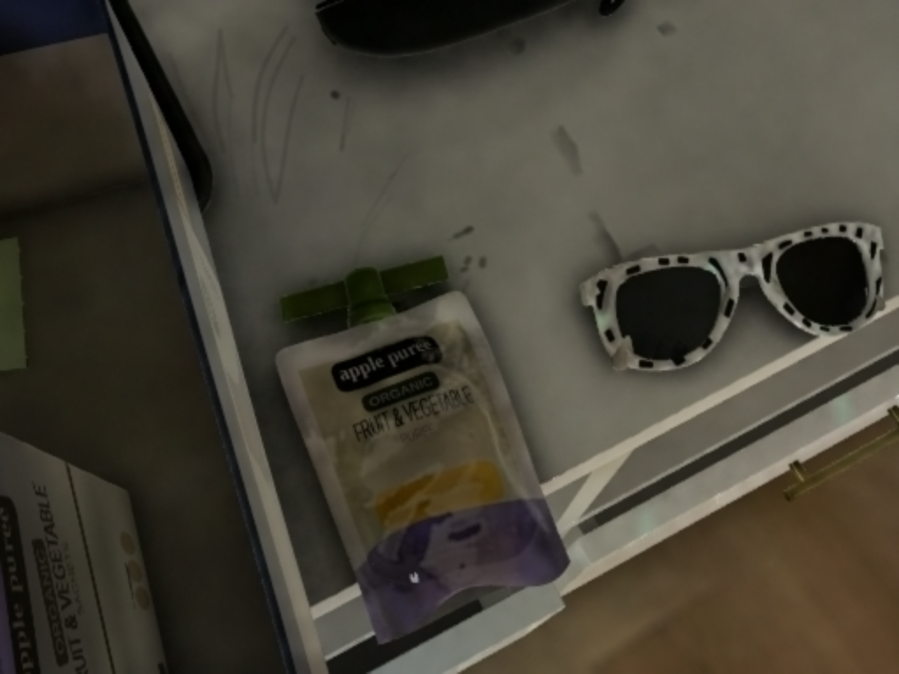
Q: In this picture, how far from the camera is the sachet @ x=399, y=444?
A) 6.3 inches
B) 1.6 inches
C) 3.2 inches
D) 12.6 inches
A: D) 12.6 inches
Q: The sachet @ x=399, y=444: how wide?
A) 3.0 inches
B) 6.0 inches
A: A) 3.0 inches
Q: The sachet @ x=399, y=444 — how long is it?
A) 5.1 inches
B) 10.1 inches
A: A) 5.1 inches
